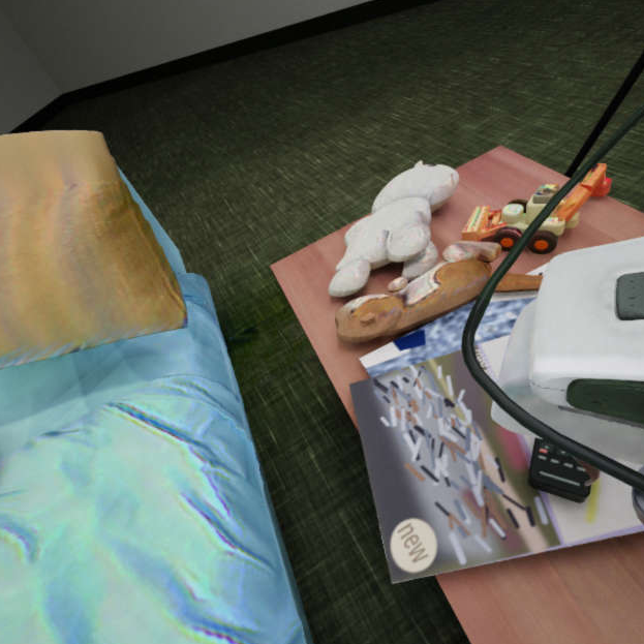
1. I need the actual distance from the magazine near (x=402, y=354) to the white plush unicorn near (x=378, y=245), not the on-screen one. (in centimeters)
15.8
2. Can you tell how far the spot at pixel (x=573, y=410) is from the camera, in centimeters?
18.3
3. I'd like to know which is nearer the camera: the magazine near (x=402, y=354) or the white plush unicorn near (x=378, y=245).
magazine
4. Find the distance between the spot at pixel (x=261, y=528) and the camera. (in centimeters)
46.1
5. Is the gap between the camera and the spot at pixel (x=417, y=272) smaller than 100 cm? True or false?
True.
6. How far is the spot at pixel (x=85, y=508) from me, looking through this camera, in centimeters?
51.4
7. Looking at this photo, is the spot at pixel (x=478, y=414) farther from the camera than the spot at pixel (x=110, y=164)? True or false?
False.
